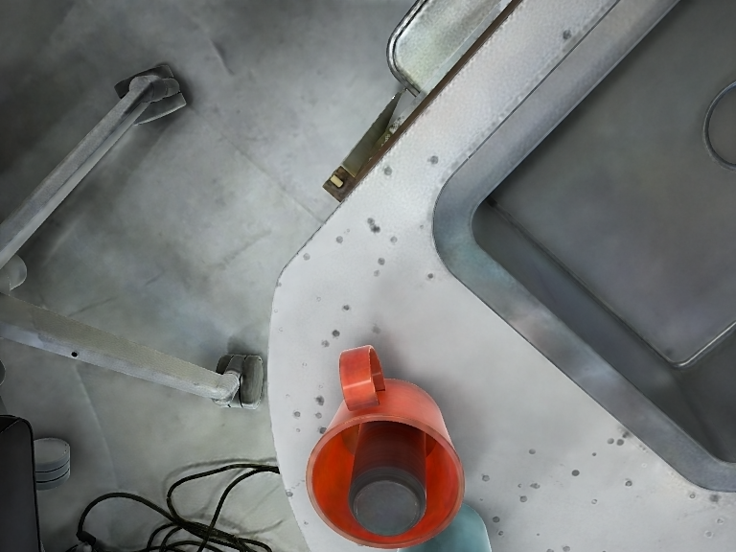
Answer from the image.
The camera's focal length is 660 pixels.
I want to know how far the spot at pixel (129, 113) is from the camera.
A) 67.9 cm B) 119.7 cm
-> A
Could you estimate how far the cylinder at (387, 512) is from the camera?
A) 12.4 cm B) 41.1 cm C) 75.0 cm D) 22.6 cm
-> D
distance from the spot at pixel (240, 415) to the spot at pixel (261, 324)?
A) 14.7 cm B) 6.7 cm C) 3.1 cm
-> A
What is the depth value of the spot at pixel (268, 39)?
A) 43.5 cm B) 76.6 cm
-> B
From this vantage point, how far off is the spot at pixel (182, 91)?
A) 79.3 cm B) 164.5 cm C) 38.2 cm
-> A
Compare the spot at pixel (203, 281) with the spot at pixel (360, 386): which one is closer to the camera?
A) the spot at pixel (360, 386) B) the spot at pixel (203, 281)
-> A
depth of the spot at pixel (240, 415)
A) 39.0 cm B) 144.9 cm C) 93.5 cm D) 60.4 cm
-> C
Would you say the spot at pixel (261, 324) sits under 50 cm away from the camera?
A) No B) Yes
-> A
